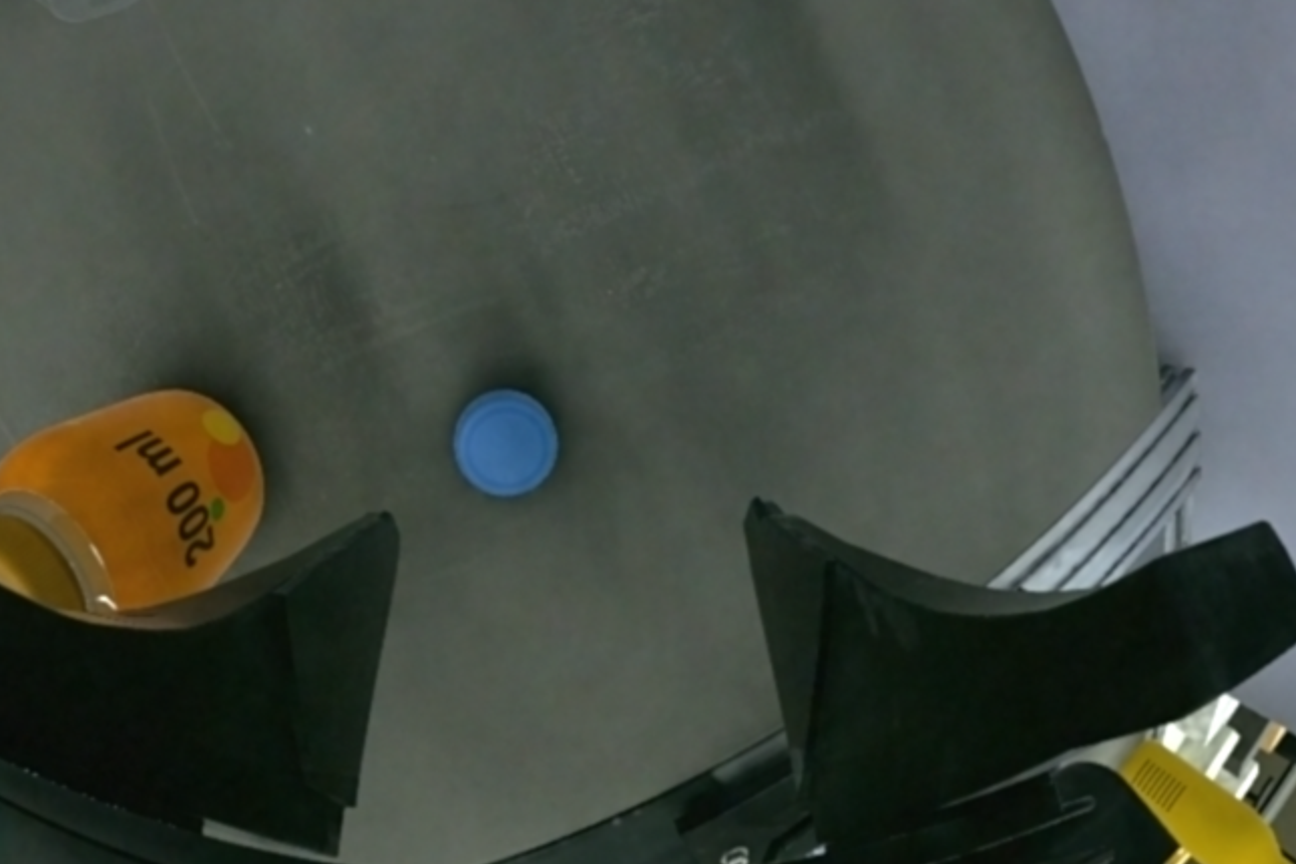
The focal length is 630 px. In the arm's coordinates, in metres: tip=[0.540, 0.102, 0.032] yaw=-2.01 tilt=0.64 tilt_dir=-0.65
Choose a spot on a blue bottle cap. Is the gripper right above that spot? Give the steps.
Blue bottle cap: at (523, 443)
Spot straight below the gripper: (538, 441)
Error right in the image ~ -0.005 m
Error up in the image ~ -0.001 m
Image right, in the arm's axes = (cos(yaw), sin(yaw)) = (cos(-2.01), sin(-2.01)) = (-0.425, -0.905)
Image up, in the arm's axes = (-sin(yaw), cos(yaw)) = (0.905, -0.425)
Move = error right * image right + error up * image up = -0.005 * (-0.425, -0.905) + (-0.001) * (0.905, -0.425) = (0.001, 0.005) m
Goal = tip + move = (0.540, 0.102) + (0.001, 0.005) = (0.541, 0.107) m
Length of the move = sqrt(0.001**2 + 0.005**2) = 0.005 m
Lined up (within 0.02 m)? 0.005 < 0.02, so yes
